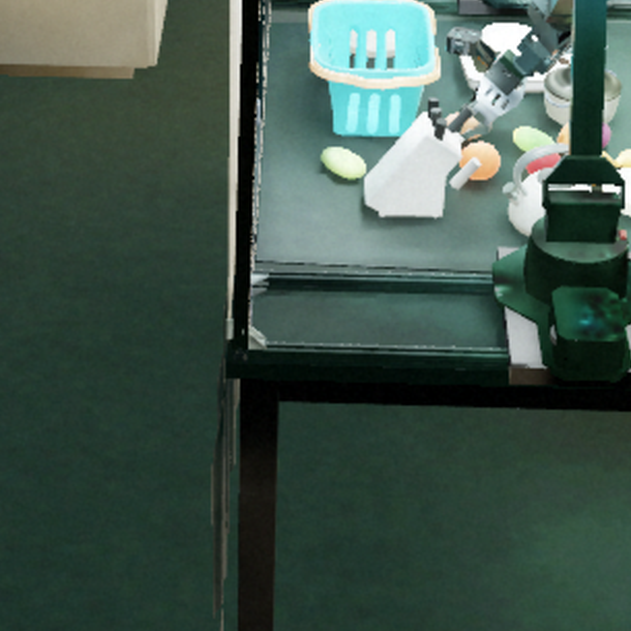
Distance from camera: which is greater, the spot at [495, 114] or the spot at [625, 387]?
The spot at [495, 114].

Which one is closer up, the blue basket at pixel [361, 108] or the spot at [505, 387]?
The spot at [505, 387].

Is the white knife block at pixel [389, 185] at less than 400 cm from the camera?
Yes.

